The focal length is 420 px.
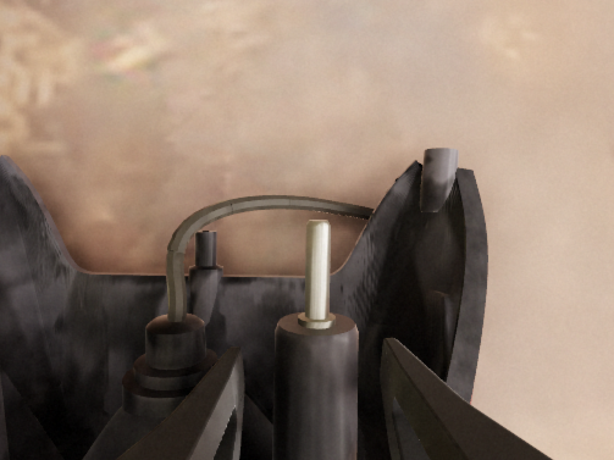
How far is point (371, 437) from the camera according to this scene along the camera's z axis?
0.14m

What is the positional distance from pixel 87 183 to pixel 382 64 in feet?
0.51

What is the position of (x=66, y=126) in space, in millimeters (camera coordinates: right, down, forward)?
(-115, -50, 204)

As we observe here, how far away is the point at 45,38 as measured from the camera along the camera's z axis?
8.45 inches

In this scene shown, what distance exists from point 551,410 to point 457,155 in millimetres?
116

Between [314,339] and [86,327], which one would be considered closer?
[314,339]

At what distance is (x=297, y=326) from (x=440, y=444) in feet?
0.13

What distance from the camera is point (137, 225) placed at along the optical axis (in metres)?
0.19

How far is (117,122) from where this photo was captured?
205mm

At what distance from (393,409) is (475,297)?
53 millimetres

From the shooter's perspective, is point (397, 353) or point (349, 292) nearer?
point (397, 353)

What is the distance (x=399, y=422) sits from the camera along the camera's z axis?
0.316ft

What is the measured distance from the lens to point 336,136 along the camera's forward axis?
206 mm

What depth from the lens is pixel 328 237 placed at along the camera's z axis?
0.313ft

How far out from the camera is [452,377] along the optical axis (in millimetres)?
119

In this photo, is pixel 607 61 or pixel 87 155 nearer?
pixel 87 155

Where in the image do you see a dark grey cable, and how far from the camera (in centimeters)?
[292, 203], 16.5 centimeters

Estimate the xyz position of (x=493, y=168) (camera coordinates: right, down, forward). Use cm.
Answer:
(8.9, -2.9, 20.4)
